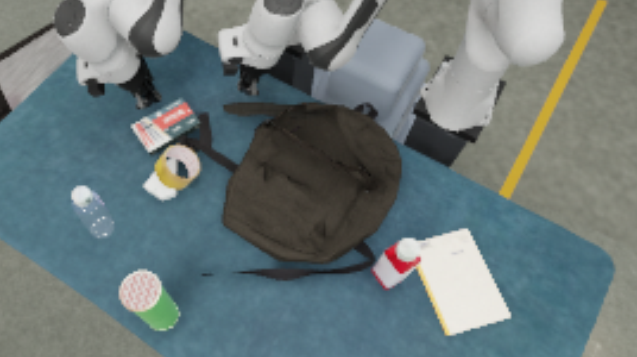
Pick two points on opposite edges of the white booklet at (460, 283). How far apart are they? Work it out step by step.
True size ≈ 20.3 cm
Endpoints: (440, 235), (478, 325)
Size in the image = √((478 − 440)² + (325 − 235)²) = 98 px
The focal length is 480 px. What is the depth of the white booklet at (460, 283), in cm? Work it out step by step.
Depth = focal length × true size / size in the image = 480 × 20.3 / 98 = 99.4 cm
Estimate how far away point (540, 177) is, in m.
2.02
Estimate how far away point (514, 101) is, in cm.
219.4
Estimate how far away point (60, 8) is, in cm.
82.5
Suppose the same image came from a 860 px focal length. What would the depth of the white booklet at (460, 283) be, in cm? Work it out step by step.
Depth = focal length × true size / size in the image = 860 × 20.3 / 98 = 178.1 cm
